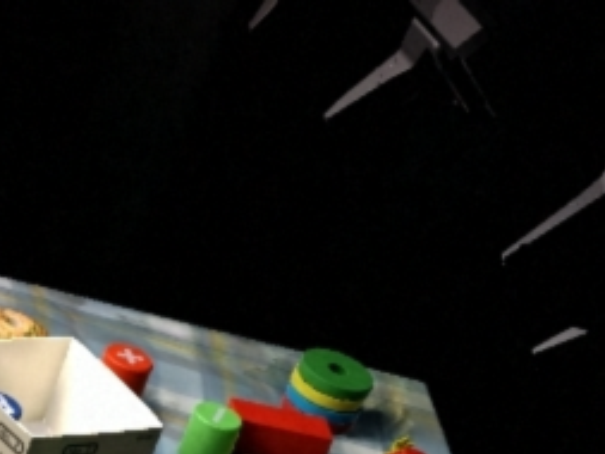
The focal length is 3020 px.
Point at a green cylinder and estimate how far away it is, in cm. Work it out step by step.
Location: (194, 450)
Edge pixels: (186, 428), (234, 447)
Apparent span = √((234 − 186)² + (447 − 428)²) = 52 px
True span ≈ 2.8 cm
Distance = focal length × true span ÷ apparent span = 3020 × 2.8 ÷ 52 = 162.6 cm
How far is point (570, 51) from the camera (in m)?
2.135
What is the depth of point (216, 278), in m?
2.204
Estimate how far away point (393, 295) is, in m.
2.229
